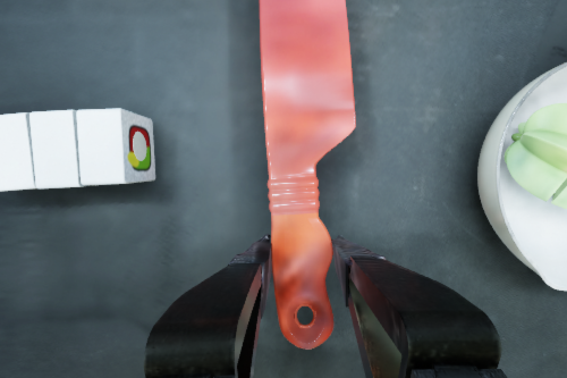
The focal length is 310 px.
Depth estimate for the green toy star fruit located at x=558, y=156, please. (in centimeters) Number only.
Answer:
14.7
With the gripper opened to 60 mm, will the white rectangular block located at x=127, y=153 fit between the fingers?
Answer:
Yes
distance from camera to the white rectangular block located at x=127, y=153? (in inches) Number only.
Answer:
6.1
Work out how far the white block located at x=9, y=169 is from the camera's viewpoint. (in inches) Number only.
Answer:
5.9
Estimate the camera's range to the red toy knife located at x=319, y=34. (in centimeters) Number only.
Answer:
13.8
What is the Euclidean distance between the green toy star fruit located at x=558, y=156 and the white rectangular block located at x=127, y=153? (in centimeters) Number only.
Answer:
20.9
